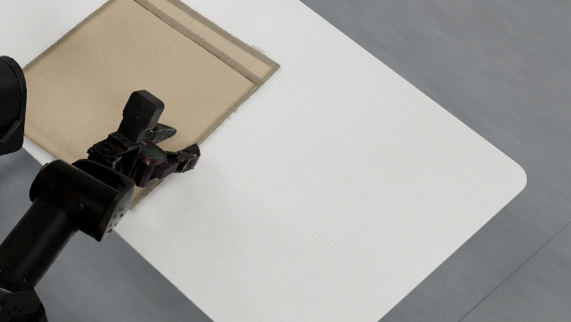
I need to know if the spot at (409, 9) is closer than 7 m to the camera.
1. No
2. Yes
2.
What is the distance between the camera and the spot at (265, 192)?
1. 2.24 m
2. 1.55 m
1.
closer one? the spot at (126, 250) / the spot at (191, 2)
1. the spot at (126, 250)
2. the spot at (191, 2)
2.
